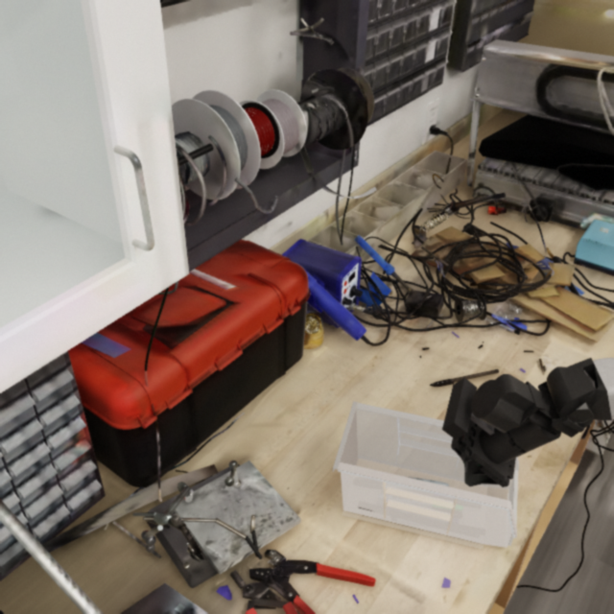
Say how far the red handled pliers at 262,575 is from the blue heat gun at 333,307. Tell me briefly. About 0.56 metres, straight-line.
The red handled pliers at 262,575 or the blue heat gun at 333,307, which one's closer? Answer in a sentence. It looks like the red handled pliers is nearer.
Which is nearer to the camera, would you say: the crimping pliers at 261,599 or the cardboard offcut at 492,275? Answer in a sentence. The crimping pliers sit closer.
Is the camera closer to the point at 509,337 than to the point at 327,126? No
